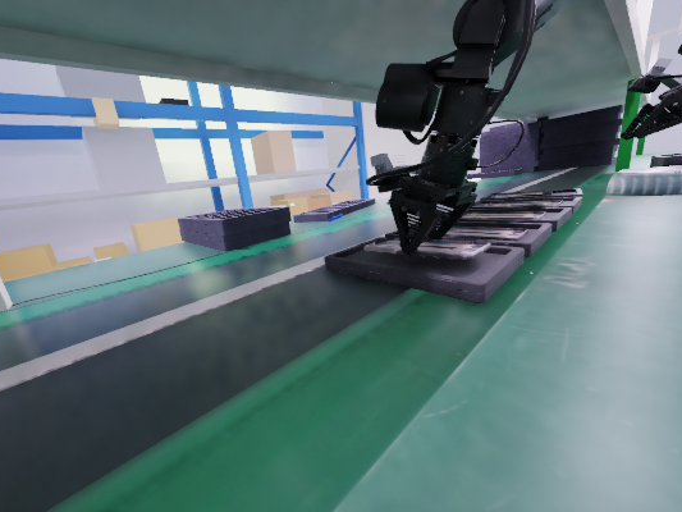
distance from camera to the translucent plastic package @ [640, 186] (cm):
79.9
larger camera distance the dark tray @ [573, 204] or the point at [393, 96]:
dark tray @ [573, 204]
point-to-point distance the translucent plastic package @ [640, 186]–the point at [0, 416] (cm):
126.8
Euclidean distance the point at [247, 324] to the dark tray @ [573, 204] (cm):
77.9
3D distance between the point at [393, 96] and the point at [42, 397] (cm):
47.0
